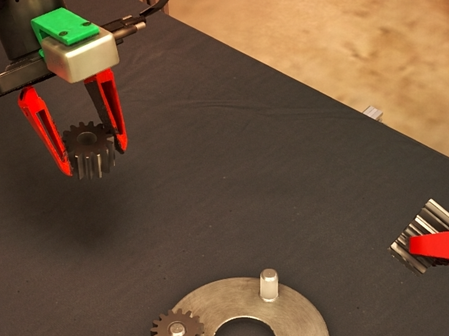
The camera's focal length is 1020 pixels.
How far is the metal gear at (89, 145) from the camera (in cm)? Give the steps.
Physical size ≈ 4.8 cm
Opposite edges: (82, 122), (100, 178)
Size in pixels = √((100 − 82)² + (178 − 122)²) = 59 px
Distance from the camera = focal length × physical size / size in pixels = 1020 × 4.8 / 59 = 83.0 cm
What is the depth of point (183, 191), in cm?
96.4
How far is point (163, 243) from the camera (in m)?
0.916
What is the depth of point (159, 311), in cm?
86.1
